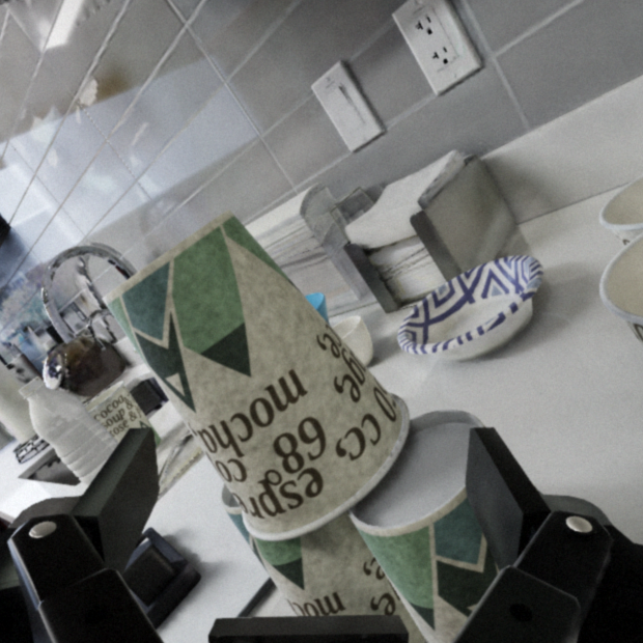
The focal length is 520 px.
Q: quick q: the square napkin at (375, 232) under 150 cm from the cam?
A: Yes
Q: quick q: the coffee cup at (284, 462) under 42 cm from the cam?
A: Yes
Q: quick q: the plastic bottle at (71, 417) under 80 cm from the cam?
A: Yes
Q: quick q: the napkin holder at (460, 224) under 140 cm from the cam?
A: Yes
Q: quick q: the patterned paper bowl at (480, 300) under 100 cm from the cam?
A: Yes
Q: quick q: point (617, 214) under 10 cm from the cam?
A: No
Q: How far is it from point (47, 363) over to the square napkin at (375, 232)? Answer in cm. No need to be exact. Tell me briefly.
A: Around 147 cm.
